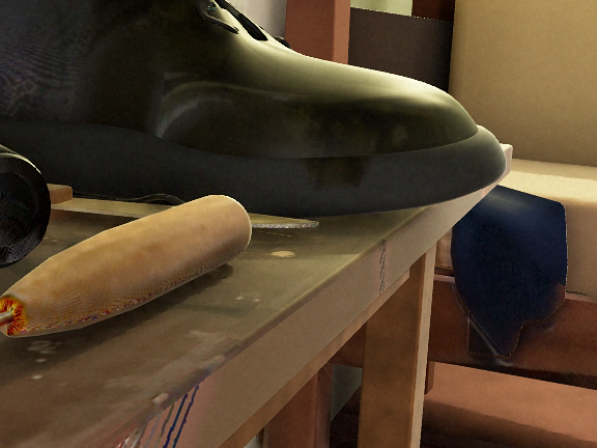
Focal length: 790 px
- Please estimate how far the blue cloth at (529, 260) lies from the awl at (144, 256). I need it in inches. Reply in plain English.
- A straight line from the blue cloth at (529, 260) to the awl at (144, 256) would be 36.3 inches long.
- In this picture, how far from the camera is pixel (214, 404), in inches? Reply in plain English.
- Measured from the camera, pixel (214, 404) is 6.4 inches away.
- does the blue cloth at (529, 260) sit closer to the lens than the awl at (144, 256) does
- nope
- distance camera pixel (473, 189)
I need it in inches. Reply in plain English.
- From where the picture was taken, pixel (473, 189) is about 11.4 inches away.
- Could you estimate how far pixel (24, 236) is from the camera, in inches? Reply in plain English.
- The camera sees pixel (24, 236) at a depth of 7.8 inches.
